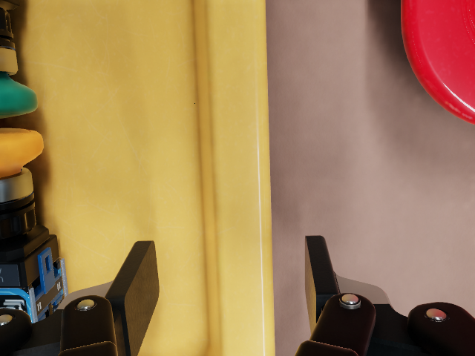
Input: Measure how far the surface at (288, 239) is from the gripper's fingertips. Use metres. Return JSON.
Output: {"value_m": 0.032}
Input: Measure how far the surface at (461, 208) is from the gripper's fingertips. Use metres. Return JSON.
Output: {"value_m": 0.089}
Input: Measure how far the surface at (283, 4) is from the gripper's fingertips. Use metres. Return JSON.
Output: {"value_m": 0.093}
